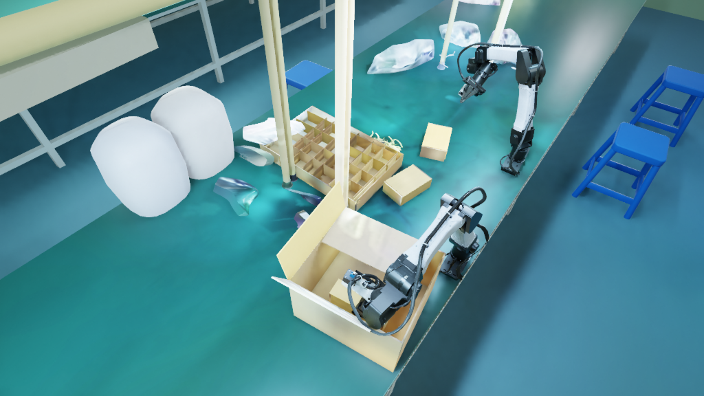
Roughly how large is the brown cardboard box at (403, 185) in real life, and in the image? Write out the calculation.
Physical size ≈ 17.9 cm
Edge pixels: (388, 196), (424, 172)
Size in the image = sqrt((424 - 388)^2 + (196 - 172)^2) = 43 px
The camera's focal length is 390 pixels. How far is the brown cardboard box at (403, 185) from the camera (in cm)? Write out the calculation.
Distance from the camera = focal length * physical size / size in the image = 390 * 17.9 / 43 = 162.3 cm
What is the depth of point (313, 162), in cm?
165.2
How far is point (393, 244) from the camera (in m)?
1.168
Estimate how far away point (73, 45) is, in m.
0.320
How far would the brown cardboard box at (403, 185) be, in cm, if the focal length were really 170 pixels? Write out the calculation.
Distance from the camera = focal length * physical size / size in the image = 170 * 17.9 / 43 = 70.8 cm
